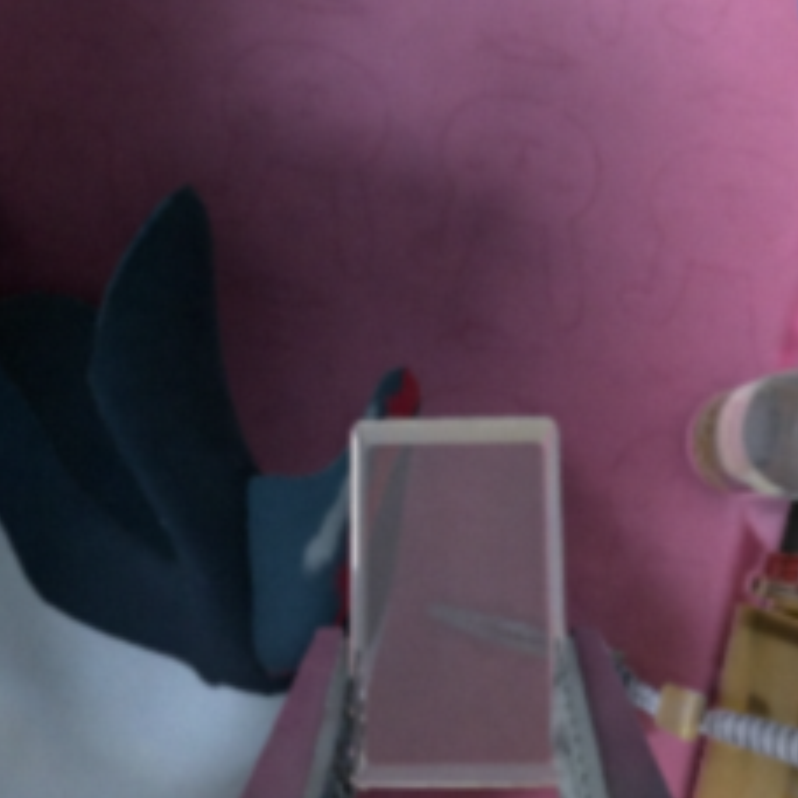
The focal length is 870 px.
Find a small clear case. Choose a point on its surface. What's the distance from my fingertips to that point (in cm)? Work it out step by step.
Where the fingertips would meet: at (457, 691), depth ≈ 15.6 cm
Small clear case: at (491, 712), depth ≈ 14.2 cm
Forward = object depth - fingertip depth = 14.2 - 15.6 = -1.4 cm
Right of the fingertips ≈ 0.6 cm
Down from the fingertips ≈ 0.0 cm
Total distance = sqrt(forward^2 + right^2 + down^2) = sqrt((-1.4)^2 + 0.6^2 + 0.0^2) = 1.5 cm
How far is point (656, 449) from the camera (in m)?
0.40
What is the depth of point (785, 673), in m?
0.34
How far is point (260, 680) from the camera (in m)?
0.26
